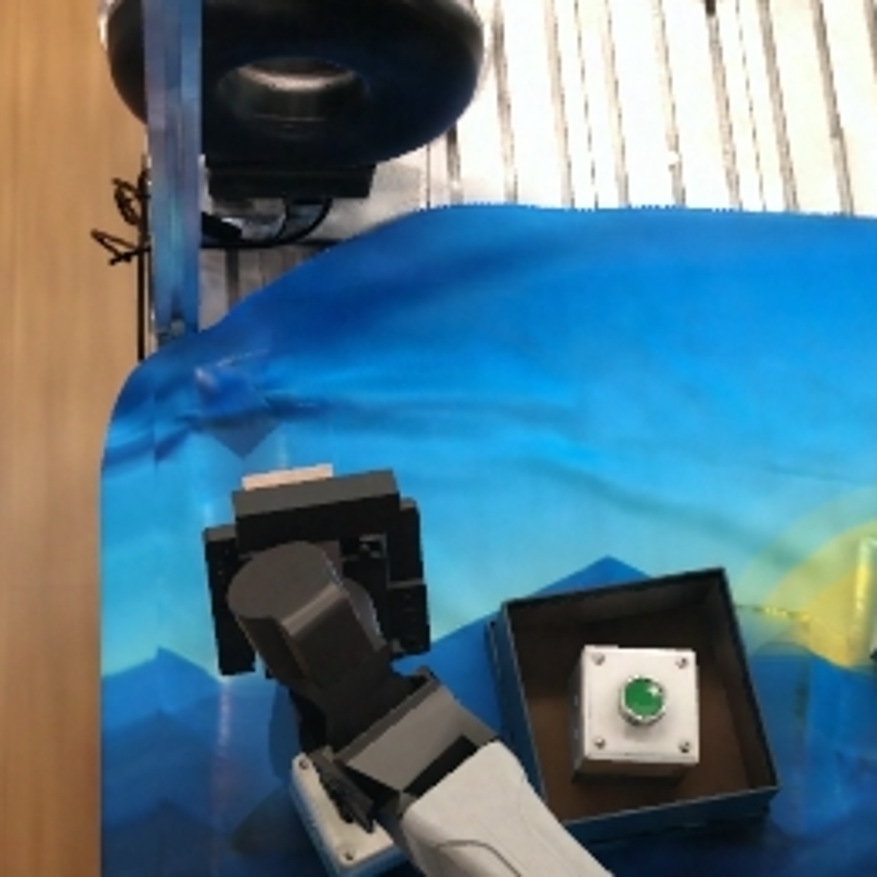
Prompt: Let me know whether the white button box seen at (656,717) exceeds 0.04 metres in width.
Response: yep

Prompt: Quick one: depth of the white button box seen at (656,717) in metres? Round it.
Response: around 1.4 metres

